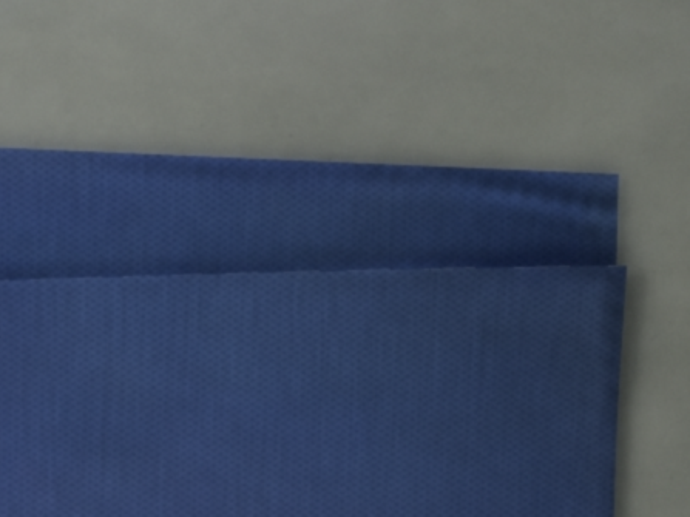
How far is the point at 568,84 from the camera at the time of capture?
0.938 ft

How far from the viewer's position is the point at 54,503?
0.879 ft

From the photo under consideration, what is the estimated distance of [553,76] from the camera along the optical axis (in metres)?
0.285

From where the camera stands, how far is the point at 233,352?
27.2 cm

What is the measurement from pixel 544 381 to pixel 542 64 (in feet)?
0.291

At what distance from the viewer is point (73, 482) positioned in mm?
268

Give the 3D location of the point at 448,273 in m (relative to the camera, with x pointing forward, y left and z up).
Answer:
(0.280, -0.028, -0.004)

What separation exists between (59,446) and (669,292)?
0.177 meters

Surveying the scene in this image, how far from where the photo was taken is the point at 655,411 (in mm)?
300

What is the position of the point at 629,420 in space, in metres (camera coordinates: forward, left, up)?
(0.299, -0.079, -0.045)

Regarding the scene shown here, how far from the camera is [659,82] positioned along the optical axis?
29.1cm

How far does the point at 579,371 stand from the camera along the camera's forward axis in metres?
0.289

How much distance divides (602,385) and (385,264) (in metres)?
0.069

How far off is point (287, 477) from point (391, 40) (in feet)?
0.411
